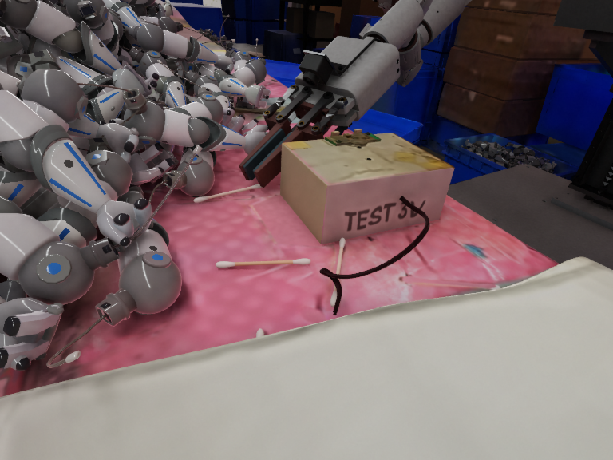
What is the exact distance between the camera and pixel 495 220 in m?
0.934

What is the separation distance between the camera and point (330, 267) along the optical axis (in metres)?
0.284

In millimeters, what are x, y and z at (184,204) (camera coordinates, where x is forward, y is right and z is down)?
(349, -111, -24)

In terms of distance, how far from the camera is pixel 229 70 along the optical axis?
57.2 cm

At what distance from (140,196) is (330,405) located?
22.5 cm

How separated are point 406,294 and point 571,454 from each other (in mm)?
124

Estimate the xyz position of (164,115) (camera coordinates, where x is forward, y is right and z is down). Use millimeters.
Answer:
(333, -124, -100)

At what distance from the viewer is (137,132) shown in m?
0.311

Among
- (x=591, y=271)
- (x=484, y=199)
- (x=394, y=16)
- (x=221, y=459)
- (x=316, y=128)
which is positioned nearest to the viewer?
(x=221, y=459)

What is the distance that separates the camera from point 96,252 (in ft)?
0.694

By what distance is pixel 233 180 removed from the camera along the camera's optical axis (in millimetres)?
397

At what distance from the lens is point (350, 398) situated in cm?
17.2

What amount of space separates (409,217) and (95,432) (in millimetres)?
267

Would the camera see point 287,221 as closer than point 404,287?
No

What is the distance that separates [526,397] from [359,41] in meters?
0.380

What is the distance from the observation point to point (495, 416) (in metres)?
0.170

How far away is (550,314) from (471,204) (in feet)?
2.686

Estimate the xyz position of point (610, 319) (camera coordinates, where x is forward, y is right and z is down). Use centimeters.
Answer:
(22.8, 18.1, 5.3)

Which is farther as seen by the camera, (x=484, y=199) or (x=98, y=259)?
(x=484, y=199)

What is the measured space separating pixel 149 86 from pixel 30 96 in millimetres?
168

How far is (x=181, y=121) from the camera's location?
34.0 centimetres

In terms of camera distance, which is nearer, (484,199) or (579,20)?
(579,20)

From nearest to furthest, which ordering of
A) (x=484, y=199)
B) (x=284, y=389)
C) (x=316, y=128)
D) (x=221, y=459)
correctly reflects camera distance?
(x=221, y=459)
(x=284, y=389)
(x=316, y=128)
(x=484, y=199)
